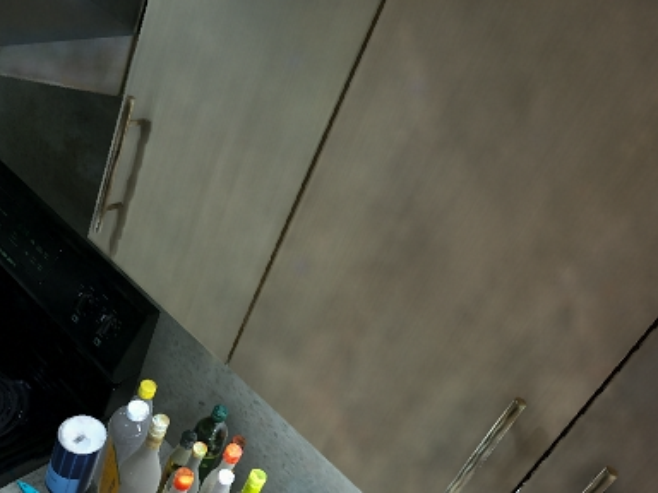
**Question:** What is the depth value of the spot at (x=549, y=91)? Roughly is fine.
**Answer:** 57cm

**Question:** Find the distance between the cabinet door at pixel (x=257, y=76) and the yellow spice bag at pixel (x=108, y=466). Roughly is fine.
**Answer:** 83cm

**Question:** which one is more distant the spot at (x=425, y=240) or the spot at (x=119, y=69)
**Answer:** the spot at (x=119, y=69)

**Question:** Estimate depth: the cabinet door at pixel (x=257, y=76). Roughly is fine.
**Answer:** 75cm

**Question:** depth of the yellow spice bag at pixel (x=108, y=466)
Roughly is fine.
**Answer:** 123cm

